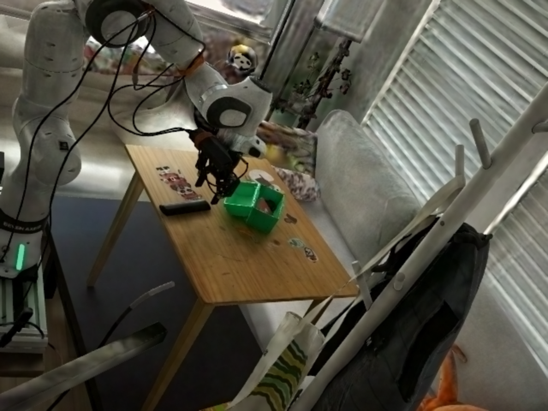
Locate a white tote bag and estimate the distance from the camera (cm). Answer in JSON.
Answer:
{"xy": [301, 337], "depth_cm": 157.5}

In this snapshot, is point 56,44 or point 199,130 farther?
point 199,130

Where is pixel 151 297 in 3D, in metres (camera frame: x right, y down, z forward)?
(-0.412, 0.309, 2.161)

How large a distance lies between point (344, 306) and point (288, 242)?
88.2cm

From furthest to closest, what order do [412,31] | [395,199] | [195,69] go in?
[412,31]
[395,199]
[195,69]

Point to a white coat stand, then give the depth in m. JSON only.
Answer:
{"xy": [408, 274], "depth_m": 1.273}

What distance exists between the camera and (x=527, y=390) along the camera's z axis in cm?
211.6

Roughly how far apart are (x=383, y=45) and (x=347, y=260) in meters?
1.203

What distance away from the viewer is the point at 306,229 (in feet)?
6.228

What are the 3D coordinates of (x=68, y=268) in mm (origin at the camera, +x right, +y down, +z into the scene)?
(-671, 205, 2100)

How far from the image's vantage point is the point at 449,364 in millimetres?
2135

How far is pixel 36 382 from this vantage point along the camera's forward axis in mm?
610

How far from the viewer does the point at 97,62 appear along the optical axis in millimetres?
2703

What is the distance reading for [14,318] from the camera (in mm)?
1459

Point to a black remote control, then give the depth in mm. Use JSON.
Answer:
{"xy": [192, 208], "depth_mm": 1705}

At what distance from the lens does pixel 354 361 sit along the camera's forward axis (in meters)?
1.369

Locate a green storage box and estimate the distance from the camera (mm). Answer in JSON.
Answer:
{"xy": [256, 217], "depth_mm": 1764}

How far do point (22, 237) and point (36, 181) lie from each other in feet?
0.630

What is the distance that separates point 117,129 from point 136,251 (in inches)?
29.03

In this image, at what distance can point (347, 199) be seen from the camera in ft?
9.834

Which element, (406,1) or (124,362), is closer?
(124,362)
